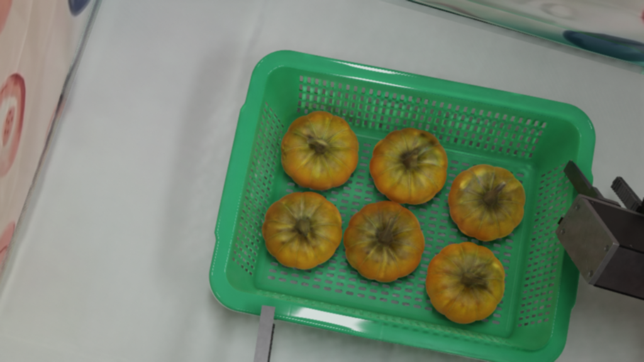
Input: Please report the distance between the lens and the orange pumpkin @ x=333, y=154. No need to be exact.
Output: 48 inches
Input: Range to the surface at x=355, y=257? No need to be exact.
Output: 47 inches
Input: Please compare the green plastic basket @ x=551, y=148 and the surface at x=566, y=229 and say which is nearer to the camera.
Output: the surface at x=566, y=229
